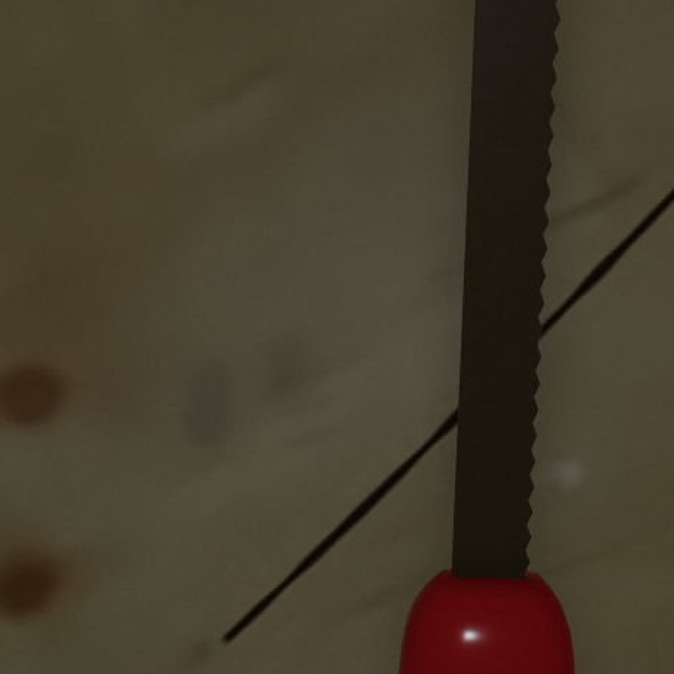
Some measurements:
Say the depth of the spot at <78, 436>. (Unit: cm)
Close to 15.7cm.

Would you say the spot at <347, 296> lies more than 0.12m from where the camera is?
Yes.

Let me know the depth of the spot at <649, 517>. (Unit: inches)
About 6.0in from the camera.

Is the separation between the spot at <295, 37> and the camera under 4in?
No.

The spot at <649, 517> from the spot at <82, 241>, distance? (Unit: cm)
roughly 8.4cm

